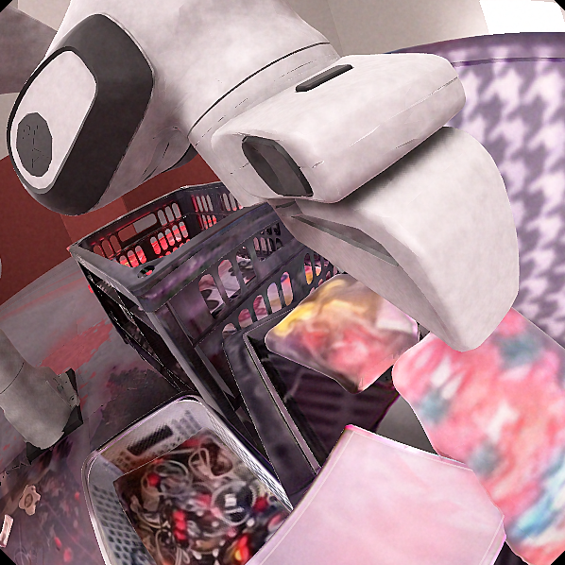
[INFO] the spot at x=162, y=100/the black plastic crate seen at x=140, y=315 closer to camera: spot at x=162, y=100
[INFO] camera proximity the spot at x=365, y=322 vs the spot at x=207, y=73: spot at x=207, y=73
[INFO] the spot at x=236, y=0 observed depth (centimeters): 6.0
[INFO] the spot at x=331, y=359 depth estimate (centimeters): 14.8
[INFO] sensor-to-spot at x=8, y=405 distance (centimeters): 25.9
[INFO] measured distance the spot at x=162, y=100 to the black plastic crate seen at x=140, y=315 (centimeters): 24.1
